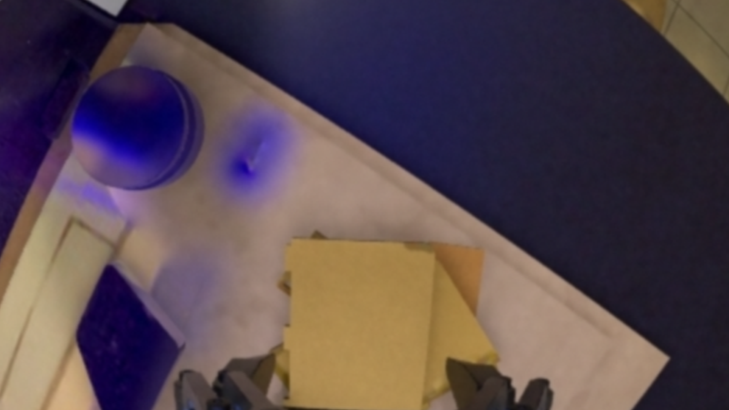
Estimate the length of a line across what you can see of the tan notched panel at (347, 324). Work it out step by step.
Physical size ≈ 7.0 cm
Endpoints: (289, 322), (429, 327)
Size in the image = √((429 − 289)² + (327 − 322)²) = 140 px
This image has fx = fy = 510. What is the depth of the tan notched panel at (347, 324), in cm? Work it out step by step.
Distance = focal length × physical size ÷ size in the image = 510 × 7.0 ÷ 140 = 25.5 cm
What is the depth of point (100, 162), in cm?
22.1
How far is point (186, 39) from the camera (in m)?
0.26
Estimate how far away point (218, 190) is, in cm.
25.7
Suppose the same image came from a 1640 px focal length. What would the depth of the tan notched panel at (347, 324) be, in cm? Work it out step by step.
Distance = focal length × physical size ÷ size in the image = 1640 × 7.0 ÷ 140 = 82.0 cm
